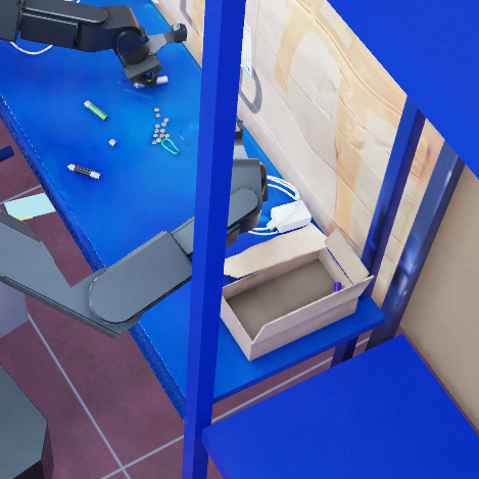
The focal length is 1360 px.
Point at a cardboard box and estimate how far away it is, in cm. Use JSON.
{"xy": [266, 326], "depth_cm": 219.0}
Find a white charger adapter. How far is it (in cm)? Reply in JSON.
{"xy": [302, 214], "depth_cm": 242.8}
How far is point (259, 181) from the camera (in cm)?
213.3
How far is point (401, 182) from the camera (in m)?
2.066
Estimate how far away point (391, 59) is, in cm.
116.6
